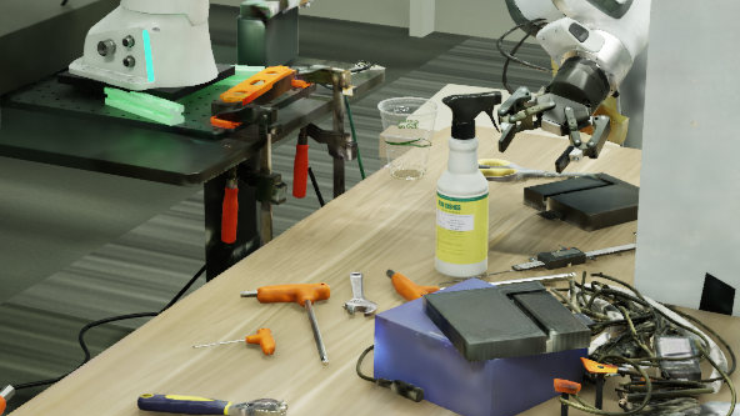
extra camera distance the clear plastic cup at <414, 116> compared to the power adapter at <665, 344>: 2 feet.
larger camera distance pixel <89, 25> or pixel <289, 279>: Pixel <89, 25>.
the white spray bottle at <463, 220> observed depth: 8 feet.
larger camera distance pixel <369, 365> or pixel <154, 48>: Pixel <154, 48>.
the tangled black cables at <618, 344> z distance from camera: 8 feet.
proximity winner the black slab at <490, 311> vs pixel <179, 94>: The black slab at <490, 311>.
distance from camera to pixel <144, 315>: 10 feet.
